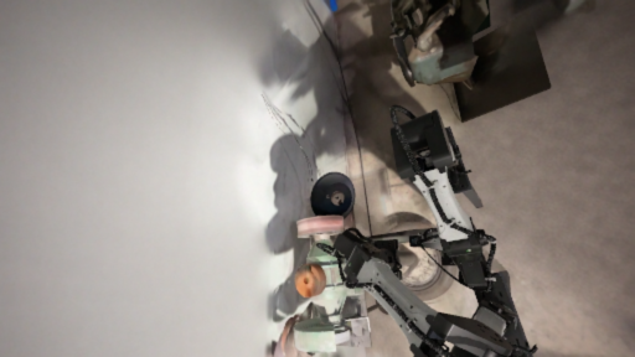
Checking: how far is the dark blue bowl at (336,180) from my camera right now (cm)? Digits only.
105.9

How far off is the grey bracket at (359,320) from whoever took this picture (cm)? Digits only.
87.2

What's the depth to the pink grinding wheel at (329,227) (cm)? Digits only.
84.3

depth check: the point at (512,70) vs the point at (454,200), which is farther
point at (512,70)

